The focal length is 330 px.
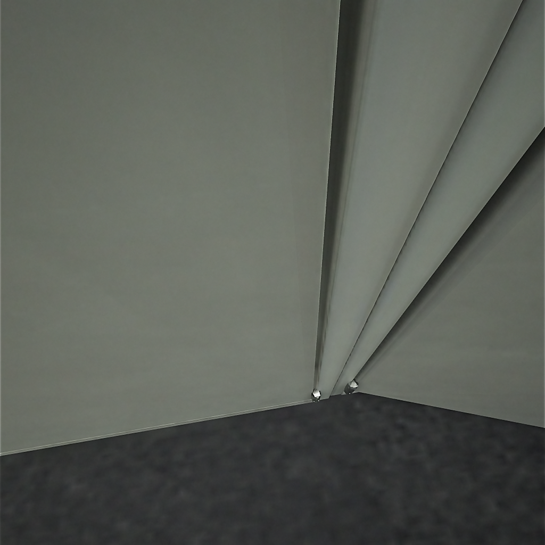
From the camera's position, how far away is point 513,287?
13.1cm

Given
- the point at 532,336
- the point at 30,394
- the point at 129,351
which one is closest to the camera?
the point at 129,351

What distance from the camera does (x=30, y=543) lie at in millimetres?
463

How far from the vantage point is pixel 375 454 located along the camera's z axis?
1.535 feet

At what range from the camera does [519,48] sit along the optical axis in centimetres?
5.4

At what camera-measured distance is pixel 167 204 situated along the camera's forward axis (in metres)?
0.066

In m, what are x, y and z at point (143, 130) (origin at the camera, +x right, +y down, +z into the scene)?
(-0.020, -0.022, 0.051)

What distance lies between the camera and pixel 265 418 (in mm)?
504

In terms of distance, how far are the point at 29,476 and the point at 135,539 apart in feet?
0.652

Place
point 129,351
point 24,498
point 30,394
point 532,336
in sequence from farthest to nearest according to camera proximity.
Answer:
point 24,498
point 30,394
point 532,336
point 129,351

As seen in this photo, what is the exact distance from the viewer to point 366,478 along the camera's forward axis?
1.497ft

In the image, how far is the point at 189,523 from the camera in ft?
1.489

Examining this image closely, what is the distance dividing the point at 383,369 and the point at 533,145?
0.256m

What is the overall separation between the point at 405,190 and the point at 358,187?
0.041 ft

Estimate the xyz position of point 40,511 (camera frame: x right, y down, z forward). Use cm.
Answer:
(-33.8, 34.9, 47.9)

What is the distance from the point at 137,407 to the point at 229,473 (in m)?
0.257

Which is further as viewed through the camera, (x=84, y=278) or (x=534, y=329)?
(x=534, y=329)

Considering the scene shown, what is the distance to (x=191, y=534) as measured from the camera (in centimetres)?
44.9

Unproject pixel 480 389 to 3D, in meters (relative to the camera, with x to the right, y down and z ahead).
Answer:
(0.191, 0.107, 0.300)

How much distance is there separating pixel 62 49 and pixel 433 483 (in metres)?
0.569

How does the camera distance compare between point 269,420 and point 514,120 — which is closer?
point 514,120

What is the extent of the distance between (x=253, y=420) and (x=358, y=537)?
0.658ft
